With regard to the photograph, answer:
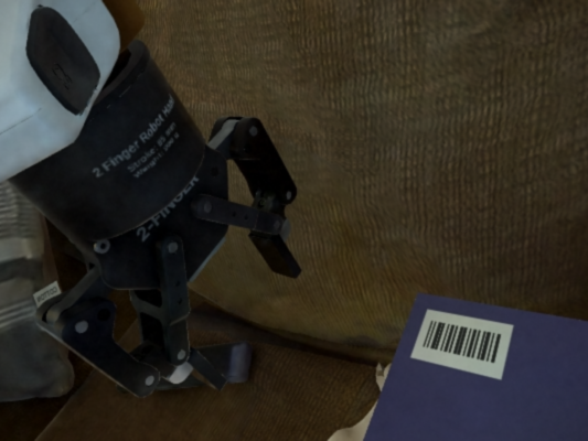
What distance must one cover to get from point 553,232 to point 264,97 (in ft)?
0.671

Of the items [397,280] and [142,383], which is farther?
[397,280]

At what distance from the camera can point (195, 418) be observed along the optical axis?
0.479 meters

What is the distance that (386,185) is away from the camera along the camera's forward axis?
0.302 metres

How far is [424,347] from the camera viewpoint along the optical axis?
235 millimetres

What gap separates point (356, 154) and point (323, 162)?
25mm

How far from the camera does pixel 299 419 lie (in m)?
0.422

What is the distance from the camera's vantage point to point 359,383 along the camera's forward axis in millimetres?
429

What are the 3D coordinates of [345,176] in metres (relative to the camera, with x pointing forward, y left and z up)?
(0.312, -0.034, 0.028)

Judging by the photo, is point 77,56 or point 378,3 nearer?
point 77,56

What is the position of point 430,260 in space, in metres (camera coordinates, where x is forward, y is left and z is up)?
(0.319, -0.091, -0.027)

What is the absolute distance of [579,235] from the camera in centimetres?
28.5

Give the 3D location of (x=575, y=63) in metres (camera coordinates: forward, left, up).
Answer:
(0.250, -0.148, 0.083)

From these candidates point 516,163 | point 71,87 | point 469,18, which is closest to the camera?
point 71,87

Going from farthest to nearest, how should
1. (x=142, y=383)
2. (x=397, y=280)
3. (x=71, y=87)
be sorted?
1. (x=397, y=280)
2. (x=142, y=383)
3. (x=71, y=87)

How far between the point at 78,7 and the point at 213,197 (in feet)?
0.356

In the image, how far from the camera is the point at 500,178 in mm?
276

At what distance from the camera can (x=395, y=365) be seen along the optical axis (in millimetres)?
235

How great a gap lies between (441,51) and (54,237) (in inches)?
27.02

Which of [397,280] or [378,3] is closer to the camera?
[378,3]

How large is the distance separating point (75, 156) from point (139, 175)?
2.3cm

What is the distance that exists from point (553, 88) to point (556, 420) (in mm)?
167

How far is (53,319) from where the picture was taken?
0.664 ft
